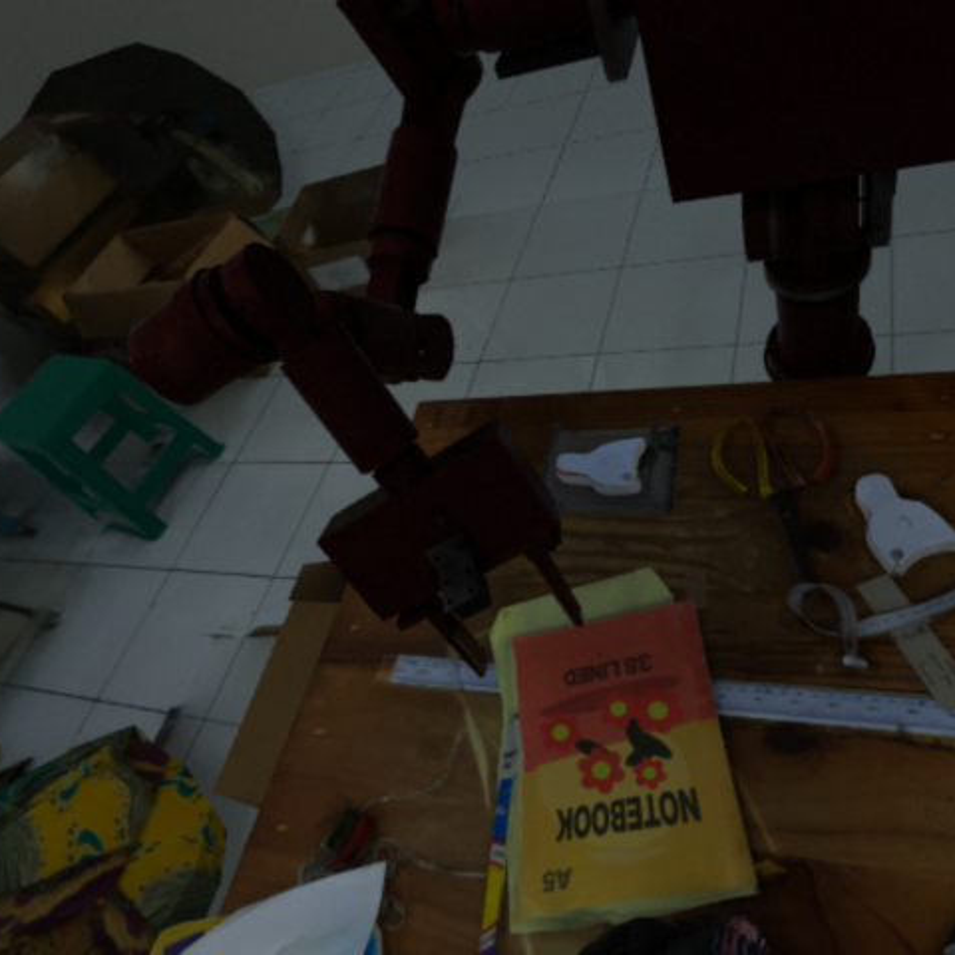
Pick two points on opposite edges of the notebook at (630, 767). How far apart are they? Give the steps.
True span ≈ 15.8 cm
Endpoints: (517, 793), (723, 746)
Apparent span = √((723 - 517)² + (793 - 746)²) = 211 px
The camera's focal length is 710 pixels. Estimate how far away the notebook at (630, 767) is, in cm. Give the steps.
Distance from the camera = focal length · true span / apparent span = 710 · 15.8 / 211 = 53.2 cm
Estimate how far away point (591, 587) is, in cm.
62.9
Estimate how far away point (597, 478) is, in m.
0.679
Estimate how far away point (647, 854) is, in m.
0.490
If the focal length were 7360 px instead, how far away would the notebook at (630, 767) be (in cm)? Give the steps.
Distance from the camera = focal length · true span / apparent span = 7360 · 15.8 / 211 = 551.1 cm
